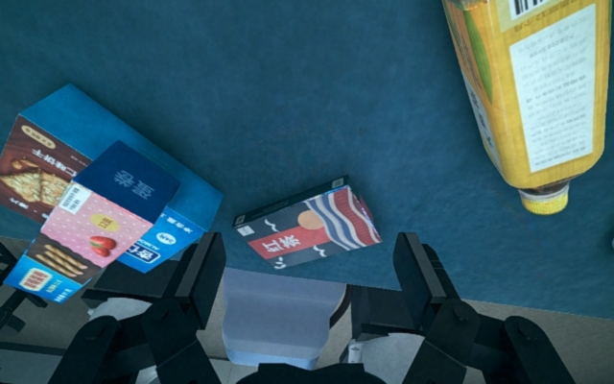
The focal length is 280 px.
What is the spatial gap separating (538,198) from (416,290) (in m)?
0.19

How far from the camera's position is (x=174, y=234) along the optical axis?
272mm

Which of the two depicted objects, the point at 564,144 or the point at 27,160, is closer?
the point at 564,144

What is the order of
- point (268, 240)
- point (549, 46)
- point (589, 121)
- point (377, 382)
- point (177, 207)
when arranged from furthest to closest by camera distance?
point (268, 240)
point (177, 207)
point (589, 121)
point (549, 46)
point (377, 382)

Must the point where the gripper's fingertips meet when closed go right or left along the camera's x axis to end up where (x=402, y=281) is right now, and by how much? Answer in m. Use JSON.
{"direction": "right", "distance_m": 0.043}

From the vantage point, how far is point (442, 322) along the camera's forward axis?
0.09 m

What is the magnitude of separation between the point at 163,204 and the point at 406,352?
1.564ft

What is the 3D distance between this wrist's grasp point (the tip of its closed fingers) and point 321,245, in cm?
18.7

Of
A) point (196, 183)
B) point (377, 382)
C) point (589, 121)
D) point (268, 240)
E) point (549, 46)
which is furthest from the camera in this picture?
point (268, 240)

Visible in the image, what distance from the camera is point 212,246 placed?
0.12 meters

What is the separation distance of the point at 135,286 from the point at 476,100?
0.57 meters

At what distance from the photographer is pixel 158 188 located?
20.4 centimetres

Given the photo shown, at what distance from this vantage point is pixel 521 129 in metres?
0.17

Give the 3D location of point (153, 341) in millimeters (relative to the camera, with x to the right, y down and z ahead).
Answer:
(-48, 46, 85)

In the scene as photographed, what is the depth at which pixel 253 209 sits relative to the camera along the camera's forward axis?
12.50 inches

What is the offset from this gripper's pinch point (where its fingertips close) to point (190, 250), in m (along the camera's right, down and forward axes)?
(-0.054, 0.003, -0.017)

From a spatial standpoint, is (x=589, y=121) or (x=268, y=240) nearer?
(x=589, y=121)

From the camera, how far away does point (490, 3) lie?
12.8 centimetres

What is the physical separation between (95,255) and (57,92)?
13.2 cm

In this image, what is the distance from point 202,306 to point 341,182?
0.18 m

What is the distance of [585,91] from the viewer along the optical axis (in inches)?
5.93

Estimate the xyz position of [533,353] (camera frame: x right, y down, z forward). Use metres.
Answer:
(0.068, 0.048, 0.082)

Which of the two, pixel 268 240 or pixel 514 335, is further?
pixel 268 240

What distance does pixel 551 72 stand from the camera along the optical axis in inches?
5.72

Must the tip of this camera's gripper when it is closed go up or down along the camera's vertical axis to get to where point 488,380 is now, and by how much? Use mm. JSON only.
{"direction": "down", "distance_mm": 42}

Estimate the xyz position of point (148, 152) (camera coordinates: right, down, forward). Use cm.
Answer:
(-14.7, -3.7, 25.5)

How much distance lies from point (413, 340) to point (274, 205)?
38.5 cm
